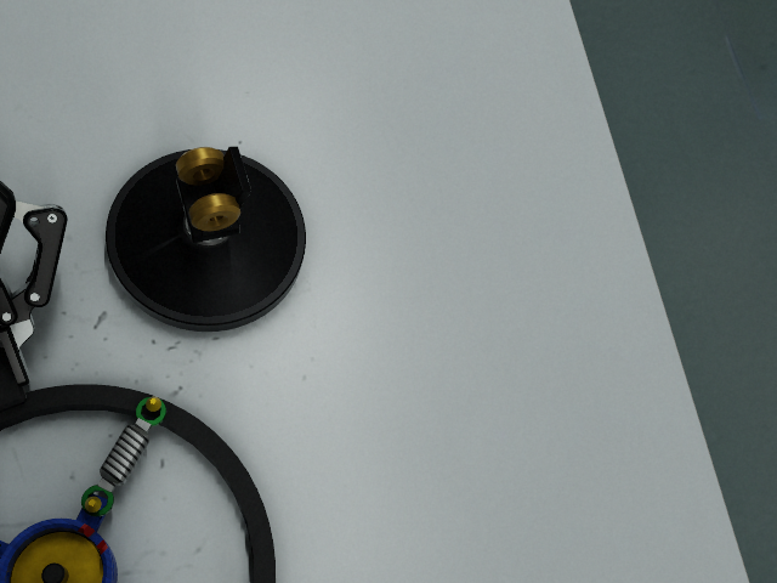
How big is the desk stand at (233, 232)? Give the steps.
Physical span ≈ 13.1 cm
Edges: (110, 263), (302, 216)
Span in pixels = √((302 − 110)² + (263 − 216)²) = 198 px
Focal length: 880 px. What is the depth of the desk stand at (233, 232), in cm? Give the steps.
Distance from the camera = focal length × physical span ÷ span in pixels = 880 × 13.1 ÷ 198 = 58.2 cm
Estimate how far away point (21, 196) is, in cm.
59.0
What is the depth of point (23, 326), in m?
0.518
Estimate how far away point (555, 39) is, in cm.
73.0
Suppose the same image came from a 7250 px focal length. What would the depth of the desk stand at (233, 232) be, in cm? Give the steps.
Distance from the camera = focal length × physical span ÷ span in pixels = 7250 × 13.1 ÷ 198 = 479.7 cm
